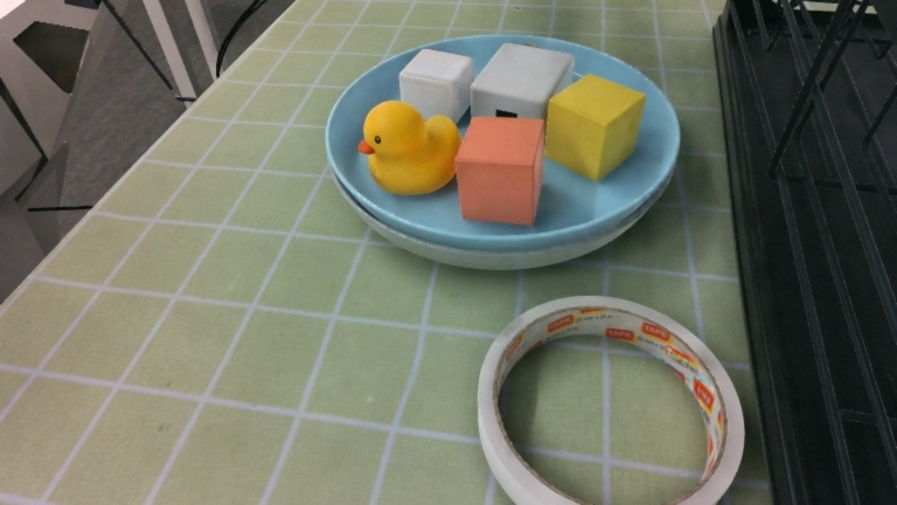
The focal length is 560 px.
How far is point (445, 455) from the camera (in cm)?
20.6
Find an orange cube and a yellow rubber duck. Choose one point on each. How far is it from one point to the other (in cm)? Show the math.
Orange cube: pixel (496, 171), depth: about 24.4 cm
Yellow rubber duck: pixel (391, 138), depth: about 26.1 cm
Offset across the image: about 5.1 cm
Depth offset = 26.1 - 24.4 = 1.7 cm
Distance = sqrt(offset across the image^2 + depth offset^2) = sqrt(5.1^2 + 1.7^2) = 5.4 cm
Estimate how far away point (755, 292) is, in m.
0.231
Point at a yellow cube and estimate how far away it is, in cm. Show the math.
Location: (588, 128)
Edge pixels: (574, 171), (608, 80)
Size in pixels = sqrt((608 - 574)^2 + (171 - 80)^2) = 97 px
Real size: about 4.8 cm
Depth = focal length * real size / size in pixels = 560 * 4.8 / 97 = 27.7 cm
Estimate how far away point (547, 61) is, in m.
0.314
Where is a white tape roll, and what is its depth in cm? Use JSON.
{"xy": [620, 319], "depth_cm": 22.7}
